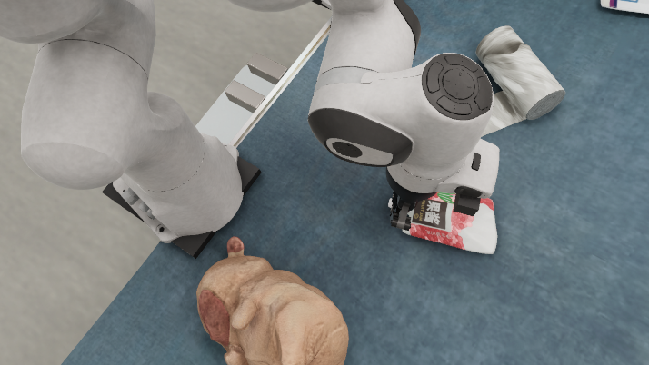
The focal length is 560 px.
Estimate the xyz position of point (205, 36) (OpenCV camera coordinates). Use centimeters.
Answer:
(-42.6, -52.4, 199.0)

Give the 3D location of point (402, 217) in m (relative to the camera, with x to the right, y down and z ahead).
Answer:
(0.101, 0.046, 0.726)

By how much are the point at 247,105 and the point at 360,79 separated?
1.615 feet

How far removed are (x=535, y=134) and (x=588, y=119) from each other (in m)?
0.08

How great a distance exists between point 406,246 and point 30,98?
1.720 feet

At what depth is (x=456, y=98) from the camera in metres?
0.51

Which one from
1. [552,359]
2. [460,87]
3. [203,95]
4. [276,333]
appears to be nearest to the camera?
[460,87]

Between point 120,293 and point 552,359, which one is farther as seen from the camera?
point 120,293

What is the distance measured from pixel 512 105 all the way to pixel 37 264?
149.9cm

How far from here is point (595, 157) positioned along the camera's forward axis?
2.722 ft

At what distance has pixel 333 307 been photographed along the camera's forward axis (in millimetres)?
687

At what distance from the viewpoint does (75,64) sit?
0.52 metres

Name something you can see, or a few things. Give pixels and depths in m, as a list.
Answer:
- tan animal toy [263,338]: 0.674 m

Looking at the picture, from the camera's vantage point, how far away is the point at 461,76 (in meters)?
0.51

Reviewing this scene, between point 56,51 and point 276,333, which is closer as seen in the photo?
point 56,51

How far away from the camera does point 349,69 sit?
55.0 cm

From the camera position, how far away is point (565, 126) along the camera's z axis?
2.809 feet

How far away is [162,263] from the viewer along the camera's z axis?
2.810ft
